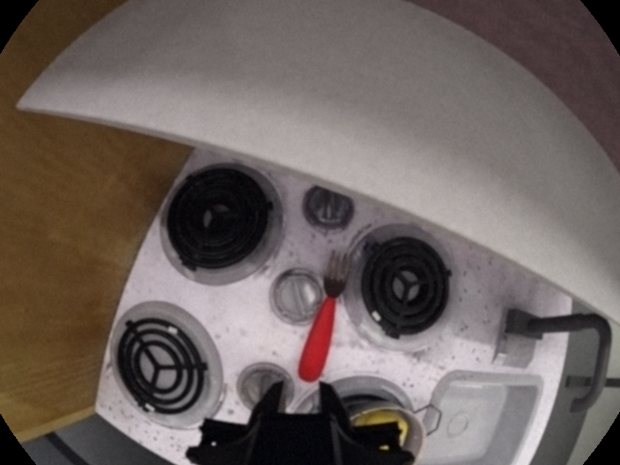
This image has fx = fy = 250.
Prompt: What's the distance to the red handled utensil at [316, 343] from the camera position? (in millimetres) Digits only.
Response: 202

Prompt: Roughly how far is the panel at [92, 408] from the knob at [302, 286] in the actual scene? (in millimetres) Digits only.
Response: 300

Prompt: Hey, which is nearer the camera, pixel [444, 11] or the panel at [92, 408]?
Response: pixel [444, 11]

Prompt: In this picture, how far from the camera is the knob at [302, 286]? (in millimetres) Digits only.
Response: 224

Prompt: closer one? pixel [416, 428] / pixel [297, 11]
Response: pixel [297, 11]

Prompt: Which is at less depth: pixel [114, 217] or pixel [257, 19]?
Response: pixel [257, 19]

